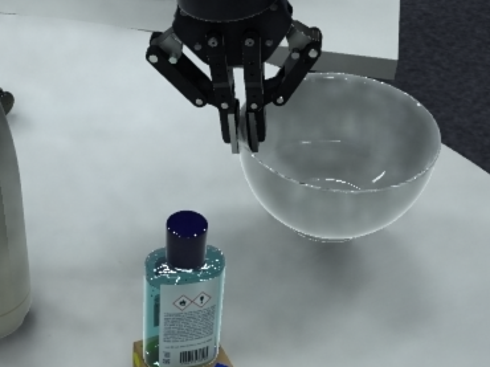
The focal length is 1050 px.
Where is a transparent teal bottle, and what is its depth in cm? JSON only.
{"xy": [179, 343], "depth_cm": 65.7}
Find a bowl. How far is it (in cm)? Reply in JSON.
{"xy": [305, 162], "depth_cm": 86.8}
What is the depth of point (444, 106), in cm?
230.8
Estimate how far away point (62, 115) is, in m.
0.967
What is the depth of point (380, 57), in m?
1.071
